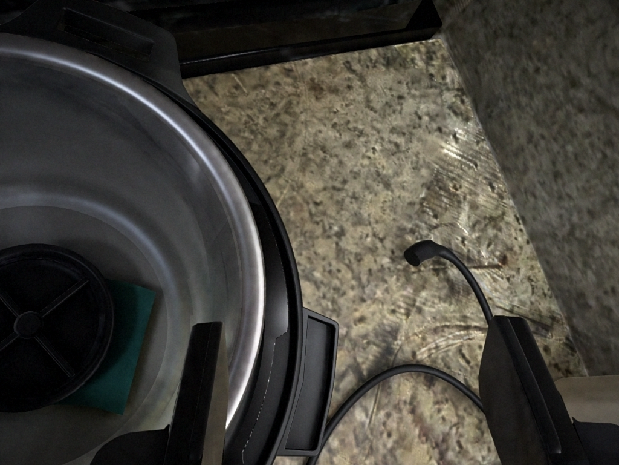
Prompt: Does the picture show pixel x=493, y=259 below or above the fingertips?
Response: Pixel x=493, y=259 appears above the fingertips in the picture.

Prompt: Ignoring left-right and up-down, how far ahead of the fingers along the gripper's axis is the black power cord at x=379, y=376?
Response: Close to 0.232 meters.

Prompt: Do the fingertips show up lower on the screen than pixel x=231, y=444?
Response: No.

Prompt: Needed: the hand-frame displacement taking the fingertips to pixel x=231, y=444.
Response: Go 0.040 meters left, 0.090 meters down and 0.045 meters forward.

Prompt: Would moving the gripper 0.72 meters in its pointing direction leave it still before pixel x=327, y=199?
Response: no

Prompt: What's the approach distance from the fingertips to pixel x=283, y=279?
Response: Estimated 0.097 meters.

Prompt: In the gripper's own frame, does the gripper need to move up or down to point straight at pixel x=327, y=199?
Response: For pointing at pixel x=327, y=199, the required vertical shift in the end effector's frame is down.

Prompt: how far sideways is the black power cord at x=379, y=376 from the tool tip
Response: Around 0.046 meters right.

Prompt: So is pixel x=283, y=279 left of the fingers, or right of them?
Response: Hmm, left.

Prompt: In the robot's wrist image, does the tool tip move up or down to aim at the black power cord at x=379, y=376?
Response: Direction: down.

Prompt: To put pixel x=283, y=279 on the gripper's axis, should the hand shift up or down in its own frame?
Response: In the gripper's own frame, the vertical direction toward pixel x=283, y=279 is down.

